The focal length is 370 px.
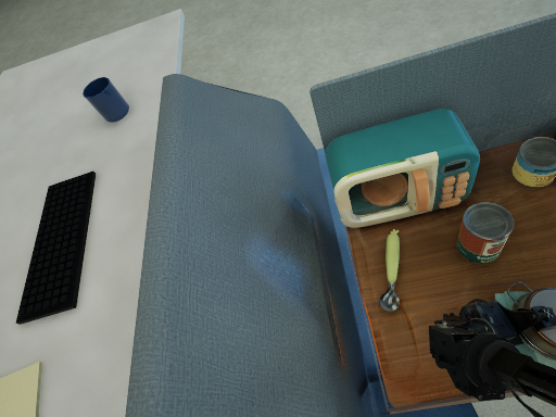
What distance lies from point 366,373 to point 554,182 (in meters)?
0.49

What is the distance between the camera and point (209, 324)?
0.55 metres

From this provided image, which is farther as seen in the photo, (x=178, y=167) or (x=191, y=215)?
(x=178, y=167)

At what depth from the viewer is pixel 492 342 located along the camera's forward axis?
338 millimetres

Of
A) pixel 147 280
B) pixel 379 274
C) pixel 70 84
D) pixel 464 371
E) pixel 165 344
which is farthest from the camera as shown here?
pixel 70 84

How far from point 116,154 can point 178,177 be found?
0.38 meters

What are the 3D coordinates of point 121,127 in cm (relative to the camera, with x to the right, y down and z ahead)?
(-43.2, -22.3, 102.3)

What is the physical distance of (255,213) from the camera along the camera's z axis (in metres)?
0.70

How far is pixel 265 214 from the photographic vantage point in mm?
710

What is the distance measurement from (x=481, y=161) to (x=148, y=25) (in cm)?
117.2

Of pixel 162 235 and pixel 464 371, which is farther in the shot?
pixel 162 235

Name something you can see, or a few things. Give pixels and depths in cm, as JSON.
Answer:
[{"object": "tomato sauce can", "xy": [490, 219], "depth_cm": 56.1}, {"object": "blue cup", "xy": [112, 98], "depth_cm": 99.1}, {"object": "teal toy microwave", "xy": [433, 165], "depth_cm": 56.5}, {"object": "computer keyboard", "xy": [59, 257], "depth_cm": 80.4}, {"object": "green-handled spoon", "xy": [391, 261], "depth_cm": 63.1}]

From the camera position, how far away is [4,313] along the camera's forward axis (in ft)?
2.56

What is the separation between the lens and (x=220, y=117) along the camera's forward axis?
0.82 m

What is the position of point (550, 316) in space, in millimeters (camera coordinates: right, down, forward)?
(326, 129, 445)

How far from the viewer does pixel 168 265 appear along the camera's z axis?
1.876ft

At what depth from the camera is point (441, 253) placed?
631 mm

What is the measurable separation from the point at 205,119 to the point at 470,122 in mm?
517
